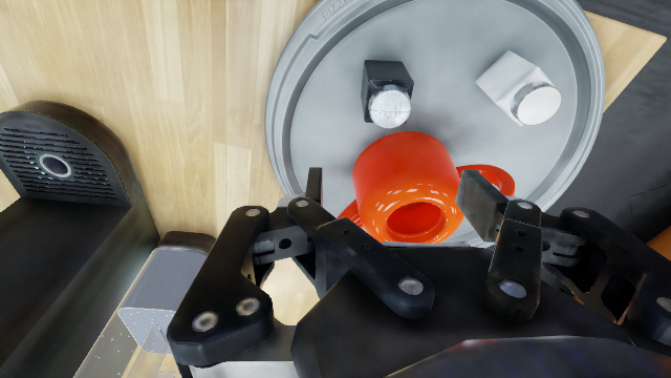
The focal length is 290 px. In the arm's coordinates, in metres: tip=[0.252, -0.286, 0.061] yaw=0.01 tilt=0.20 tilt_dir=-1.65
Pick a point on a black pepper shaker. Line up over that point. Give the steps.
Black pepper shaker: pixel (393, 78)
Spot straight below the gripper: (376, 124)
Gap right in the picture ≈ 0.011 m
Gap up in the picture ≈ 0.029 m
Picture right, in the arm's axes = (cos(yaw), sin(yaw)) = (cos(0.01), sin(0.01)) = (1.000, 0.010)
Picture up, in the arm's axes = (-sin(yaw), cos(yaw)) = (-0.010, 1.000)
Move = gap right * picture right + gap up * picture up = 0.011 * (1.000, 0.010) + 0.029 * (-0.010, 1.000) = (0.011, 0.029) m
Target = tip + move = (0.252, -0.286) + (0.011, 0.029) = (0.263, -0.257) m
Distance to move = sqrt(0.011^2 + 0.029^2) = 0.031 m
Already lined up (within 0.02 m)? 0.031 >= 0.02, so no
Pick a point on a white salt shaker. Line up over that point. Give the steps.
White salt shaker: pixel (509, 88)
Spot straight below the gripper: (376, 124)
Gap right in the picture ≈ 0.102 m
Gap up in the picture ≈ 0.022 m
Picture right, in the arm's axes = (cos(yaw), sin(yaw)) = (cos(0.01), sin(0.01)) = (1.000, 0.010)
Picture up, in the arm's axes = (-sin(yaw), cos(yaw)) = (-0.010, 1.000)
Move = gap right * picture right + gap up * picture up = 0.102 * (1.000, 0.010) + 0.022 * (-0.010, 1.000) = (0.102, 0.023) m
Target = tip + move = (0.252, -0.286) + (0.102, 0.023) = (0.354, -0.263) m
Distance to move = sqrt(0.102^2 + 0.023^2) = 0.105 m
Already lined up (within 0.02 m)? 0.105 >= 0.02, so no
